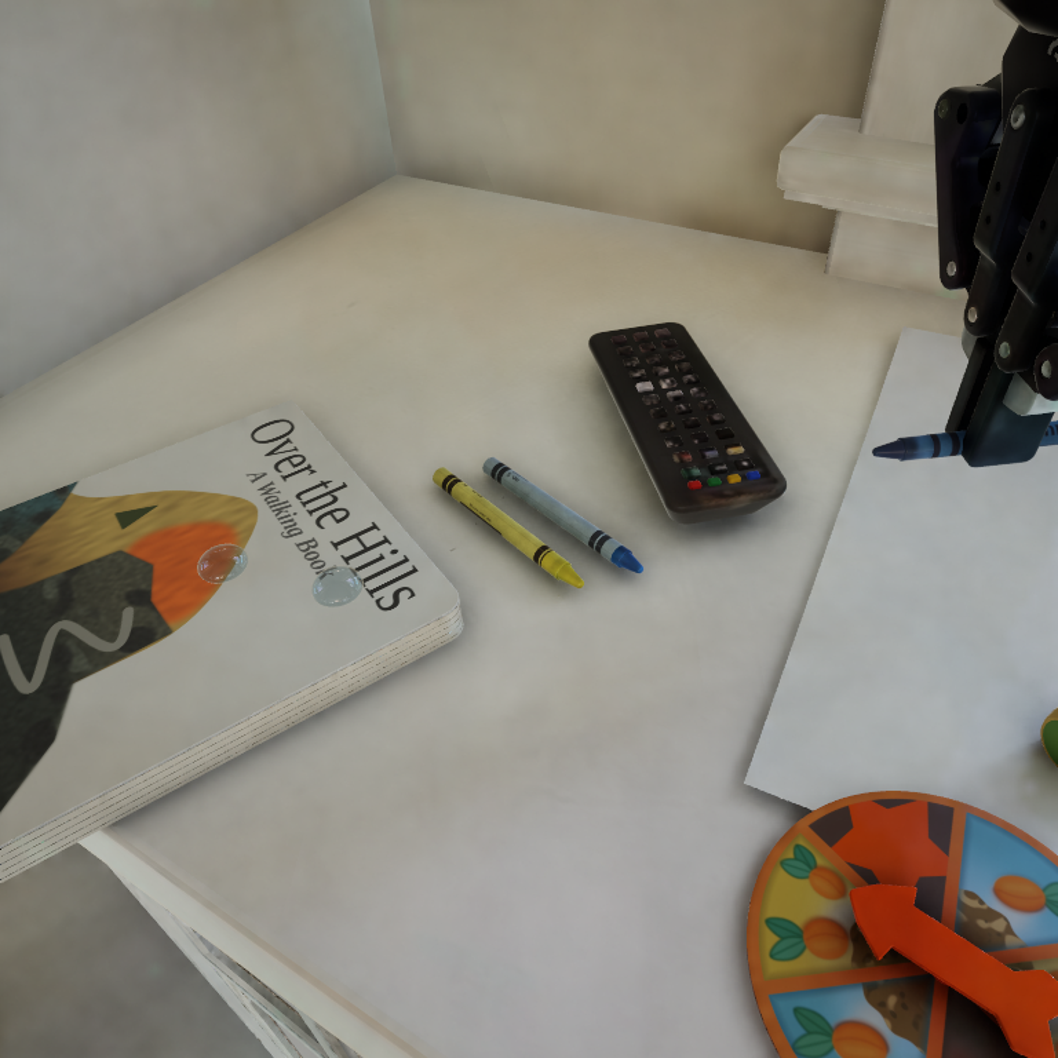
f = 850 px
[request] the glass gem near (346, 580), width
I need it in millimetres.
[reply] 18 millimeters
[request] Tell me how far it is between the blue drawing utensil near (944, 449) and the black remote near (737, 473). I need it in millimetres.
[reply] 81 millimeters
